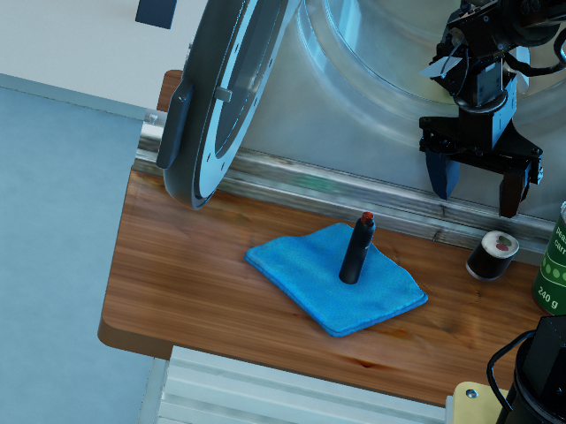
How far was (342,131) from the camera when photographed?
1.818 metres

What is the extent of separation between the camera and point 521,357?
1.554 metres

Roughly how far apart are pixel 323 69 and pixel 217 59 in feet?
1.007

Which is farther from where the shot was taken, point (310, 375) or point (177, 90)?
point (310, 375)

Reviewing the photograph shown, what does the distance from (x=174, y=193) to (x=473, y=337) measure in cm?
31.2

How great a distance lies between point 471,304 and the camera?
1809 mm

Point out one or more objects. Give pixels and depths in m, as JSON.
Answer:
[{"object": "blue cloth", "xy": [336, 312], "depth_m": 1.750}, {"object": "grey washing machine door", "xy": [220, 38], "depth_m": 1.499}]

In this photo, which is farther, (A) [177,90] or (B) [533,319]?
(B) [533,319]

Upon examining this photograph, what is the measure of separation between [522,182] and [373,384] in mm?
193

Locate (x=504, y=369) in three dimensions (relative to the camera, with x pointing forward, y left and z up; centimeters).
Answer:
(175.1, -17.0, -12.1)

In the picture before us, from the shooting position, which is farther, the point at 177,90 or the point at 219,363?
the point at 219,363

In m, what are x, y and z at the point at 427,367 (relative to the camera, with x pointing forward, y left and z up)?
(1.732, -0.110, -0.118)

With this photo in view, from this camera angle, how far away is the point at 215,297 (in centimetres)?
174.1

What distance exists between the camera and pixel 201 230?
1805mm

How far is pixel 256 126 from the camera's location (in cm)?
182.2

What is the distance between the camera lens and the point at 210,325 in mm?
1712

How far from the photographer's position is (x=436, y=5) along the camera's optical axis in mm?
1893

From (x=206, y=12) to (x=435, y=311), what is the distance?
39.3cm
